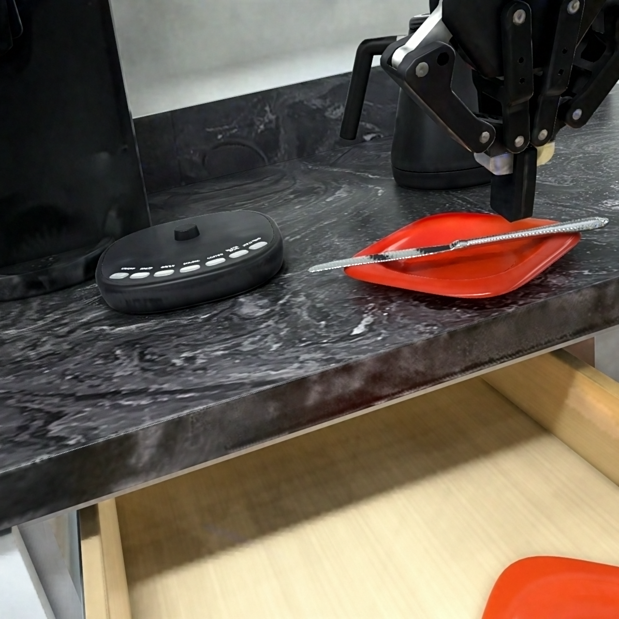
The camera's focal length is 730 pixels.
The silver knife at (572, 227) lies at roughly 0.54 m from the camera.
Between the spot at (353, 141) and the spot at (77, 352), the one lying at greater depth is the spot at (353, 141).
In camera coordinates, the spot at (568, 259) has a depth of 0.55 m.
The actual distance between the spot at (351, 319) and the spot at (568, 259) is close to 0.17 m.
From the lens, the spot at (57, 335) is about 0.58 m away.
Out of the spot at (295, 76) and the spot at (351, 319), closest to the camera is the spot at (351, 319).
